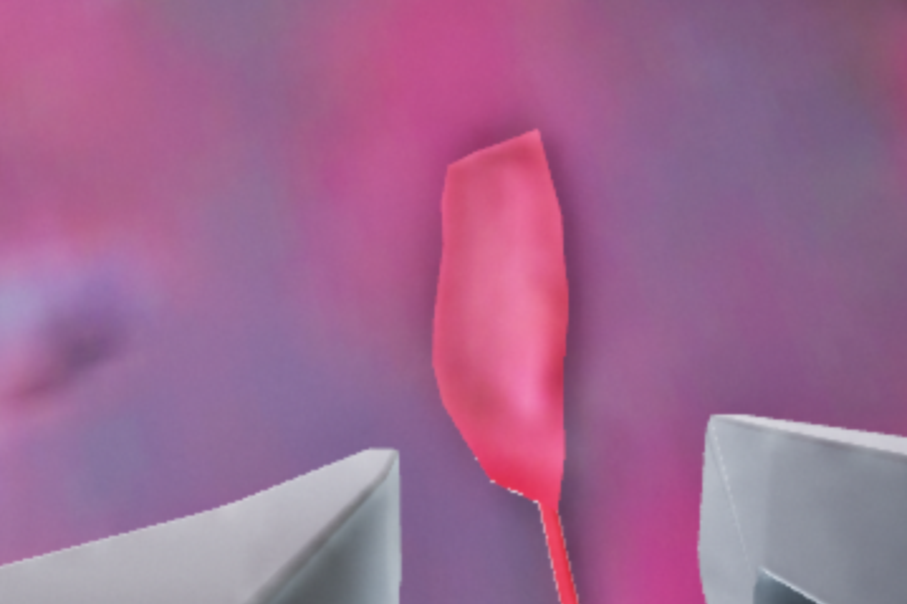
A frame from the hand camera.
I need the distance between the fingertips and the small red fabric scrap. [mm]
Approx. 38 millimetres.
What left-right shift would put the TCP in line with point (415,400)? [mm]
Left: 13 millimetres.
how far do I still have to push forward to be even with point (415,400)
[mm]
Approx. 38 millimetres.
